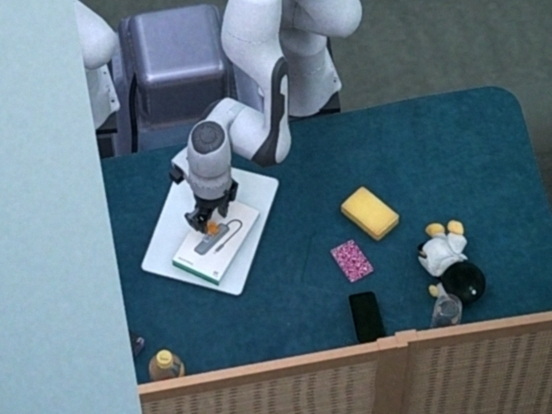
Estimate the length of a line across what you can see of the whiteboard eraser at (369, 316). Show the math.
True span ≈ 6.0 cm
Endpoints: (352, 320), (380, 314)
Span in the image = √((380 − 352)² + (320 − 314)²) = 29 px
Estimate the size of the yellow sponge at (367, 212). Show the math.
True span ≈ 11.2 cm
Endpoints: (349, 197), (389, 230)
Span in the image = √((389 − 349)² + (230 − 197)²) = 52 px
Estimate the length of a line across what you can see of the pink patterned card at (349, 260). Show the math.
True span ≈ 5.4 cm
Endpoints: (341, 267), (361, 253)
Span in the image = √((361 − 341)² + (267 − 253)²) = 24 px
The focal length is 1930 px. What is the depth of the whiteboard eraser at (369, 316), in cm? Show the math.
Depth = focal length × true span / span in the image = 1930 × 6.0 / 29 = 399.3 cm
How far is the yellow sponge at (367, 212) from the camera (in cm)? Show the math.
Depth = focal length × true span / span in the image = 1930 × 11.2 / 52 = 415.7 cm
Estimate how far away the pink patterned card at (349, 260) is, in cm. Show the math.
Depth = focal length × true span / span in the image = 1930 × 5.4 / 24 = 434.2 cm
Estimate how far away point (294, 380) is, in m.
2.958
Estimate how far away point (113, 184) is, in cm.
423.8
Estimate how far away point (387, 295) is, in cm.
407.6
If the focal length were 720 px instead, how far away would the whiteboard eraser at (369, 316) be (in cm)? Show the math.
Depth = focal length × true span / span in the image = 720 × 6.0 / 29 = 149.0 cm
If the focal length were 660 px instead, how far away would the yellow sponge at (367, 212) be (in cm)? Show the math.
Depth = focal length × true span / span in the image = 660 × 11.2 / 52 = 142.2 cm
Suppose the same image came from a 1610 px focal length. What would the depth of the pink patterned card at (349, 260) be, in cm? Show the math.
Depth = focal length × true span / span in the image = 1610 × 5.4 / 24 = 362.2 cm
